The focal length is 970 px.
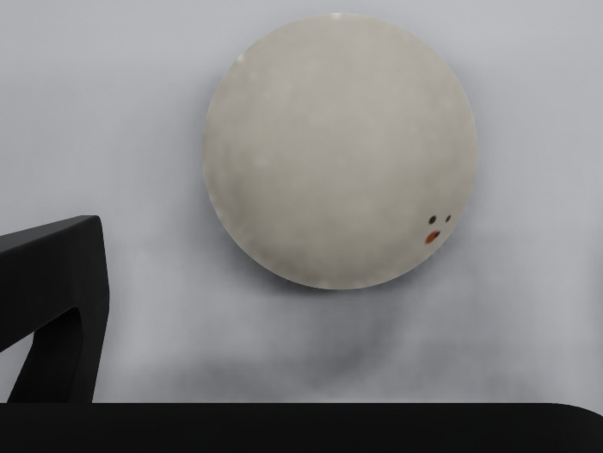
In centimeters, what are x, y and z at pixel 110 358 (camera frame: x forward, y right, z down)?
(15.3, -3.0, 2.0)

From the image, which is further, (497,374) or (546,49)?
(546,49)

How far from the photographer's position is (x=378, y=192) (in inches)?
4.87

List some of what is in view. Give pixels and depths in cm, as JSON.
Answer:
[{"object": "ball", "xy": [330, 154], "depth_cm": 12.2}]

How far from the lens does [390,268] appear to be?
0.436 ft

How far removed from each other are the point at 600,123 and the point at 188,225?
0.072 metres

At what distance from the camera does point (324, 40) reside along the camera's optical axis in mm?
128

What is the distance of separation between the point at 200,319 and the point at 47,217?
3.1 centimetres

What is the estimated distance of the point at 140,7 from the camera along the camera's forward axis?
177 mm

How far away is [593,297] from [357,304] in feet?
0.123

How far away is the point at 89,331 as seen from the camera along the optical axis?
126mm

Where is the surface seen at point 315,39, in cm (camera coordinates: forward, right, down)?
(12.8, 0.2, -2.5)

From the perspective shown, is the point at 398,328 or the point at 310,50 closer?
the point at 310,50

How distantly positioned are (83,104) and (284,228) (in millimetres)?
59

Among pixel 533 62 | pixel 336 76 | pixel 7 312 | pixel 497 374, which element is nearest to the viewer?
pixel 7 312

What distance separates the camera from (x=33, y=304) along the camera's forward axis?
0.104 m

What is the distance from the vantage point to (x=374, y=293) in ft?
0.510

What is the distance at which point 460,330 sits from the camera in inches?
6.01
